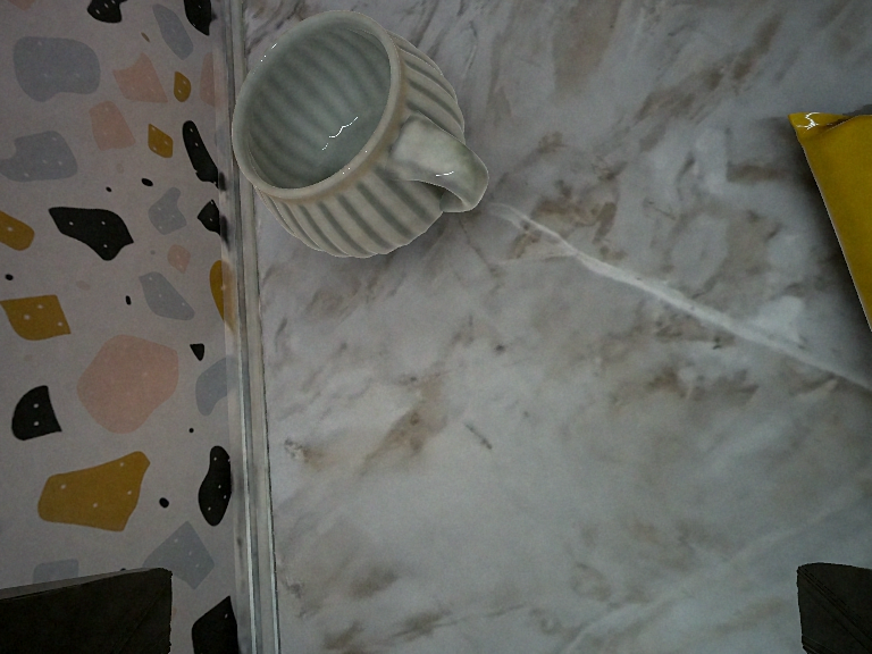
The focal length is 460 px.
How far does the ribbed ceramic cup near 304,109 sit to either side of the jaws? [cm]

8.0 cm to the left

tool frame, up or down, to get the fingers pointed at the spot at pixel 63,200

Up

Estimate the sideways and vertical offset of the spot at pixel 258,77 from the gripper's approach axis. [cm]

9.0 cm to the left, 15.7 cm up

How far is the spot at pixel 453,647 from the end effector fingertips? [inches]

About 6.7 in

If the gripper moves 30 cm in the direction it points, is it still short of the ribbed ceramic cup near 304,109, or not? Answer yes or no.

No

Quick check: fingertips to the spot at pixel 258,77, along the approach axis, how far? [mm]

About 143 mm

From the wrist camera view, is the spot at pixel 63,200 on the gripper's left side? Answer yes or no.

Yes

